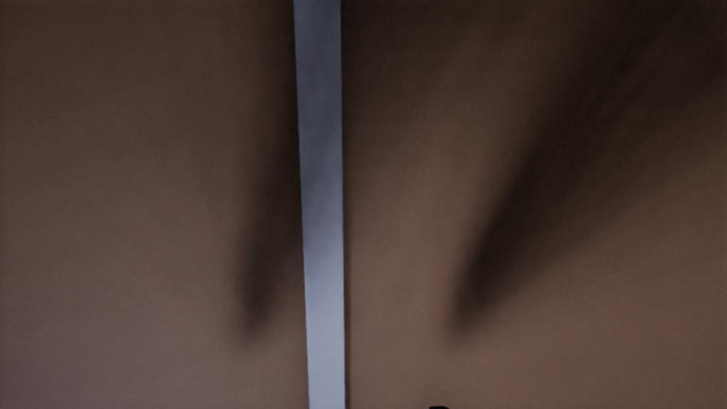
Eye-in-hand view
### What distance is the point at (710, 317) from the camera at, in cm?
roughly 12.0 centimetres

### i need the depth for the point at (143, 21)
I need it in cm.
roughly 9.4 centimetres

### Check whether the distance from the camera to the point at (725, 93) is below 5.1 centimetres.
no

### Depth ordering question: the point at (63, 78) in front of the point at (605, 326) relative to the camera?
yes

